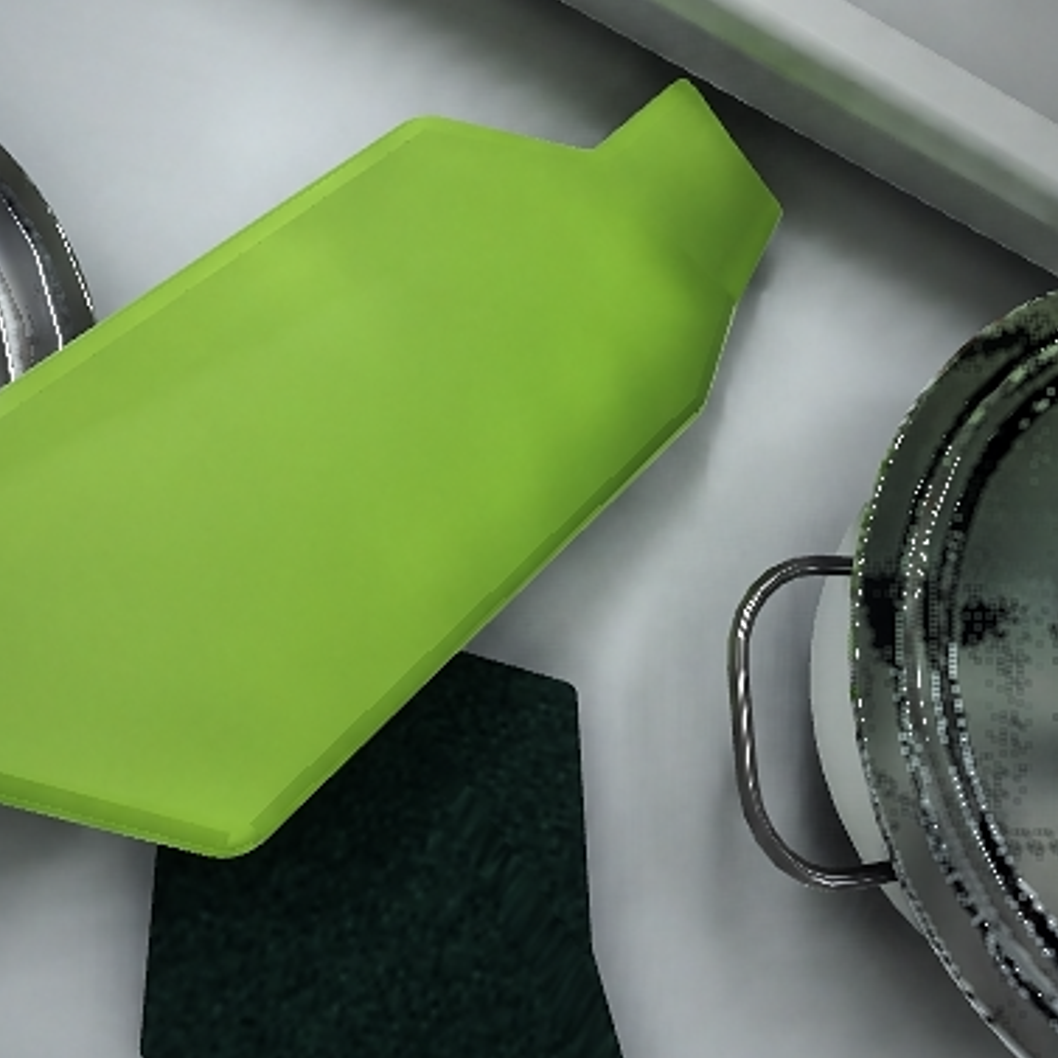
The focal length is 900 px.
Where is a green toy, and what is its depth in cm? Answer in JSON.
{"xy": [430, 399], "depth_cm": 9.9}
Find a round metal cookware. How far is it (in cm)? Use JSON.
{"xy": [43, 225], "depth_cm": 9.9}
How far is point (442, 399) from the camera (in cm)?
10.0
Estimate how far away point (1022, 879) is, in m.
0.090
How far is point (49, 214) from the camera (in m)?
0.099
